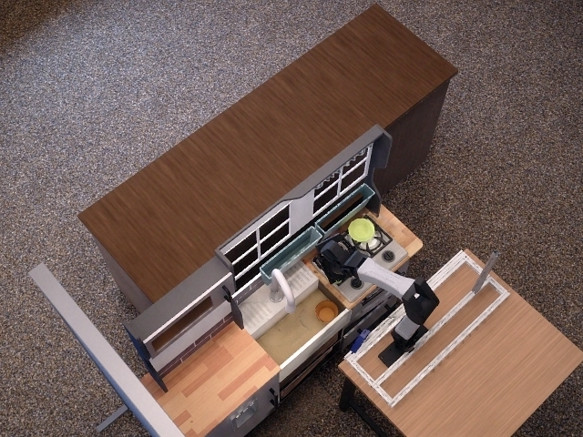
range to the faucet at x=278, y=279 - 257 cm
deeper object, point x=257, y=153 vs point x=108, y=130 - point x=108, y=130
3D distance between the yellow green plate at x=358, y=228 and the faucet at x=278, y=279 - 46 cm
